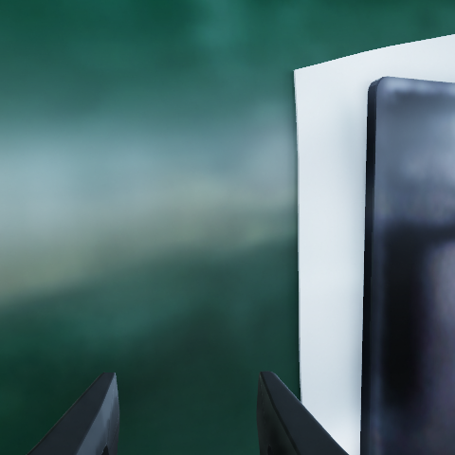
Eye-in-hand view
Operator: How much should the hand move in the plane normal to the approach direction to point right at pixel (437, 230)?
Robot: It's 11.4 cm right and 1.6 cm down.
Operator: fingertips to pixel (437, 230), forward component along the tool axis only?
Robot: That'd be 11.7 cm.
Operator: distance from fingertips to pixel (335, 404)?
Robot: About 12.3 cm.
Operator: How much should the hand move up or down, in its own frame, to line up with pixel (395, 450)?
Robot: Offset is 10.0 cm down.
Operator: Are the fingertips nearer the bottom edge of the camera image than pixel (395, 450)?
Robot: No.
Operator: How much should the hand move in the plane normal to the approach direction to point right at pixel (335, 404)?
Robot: Move 6.4 cm right and 7.7 cm down.
